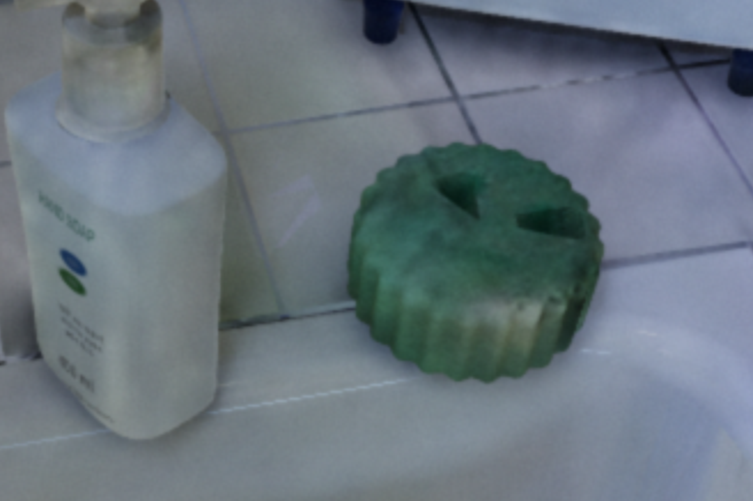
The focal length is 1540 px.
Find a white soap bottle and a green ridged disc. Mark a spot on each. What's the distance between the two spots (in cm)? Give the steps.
White soap bottle: at (120, 240), depth ≈ 49.2 cm
Green ridged disc: at (453, 226), depth ≈ 60.5 cm
Difference across the image ≈ 11.7 cm
Depth difference = 60.5 − 49.2 = 11.3 cm
Total distance = √(difference across the image² + depth difference²) = √(11.7² + 11.3²) = 16.3 cm
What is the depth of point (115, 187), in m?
0.48
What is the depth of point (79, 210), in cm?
49.5
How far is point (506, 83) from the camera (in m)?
0.73
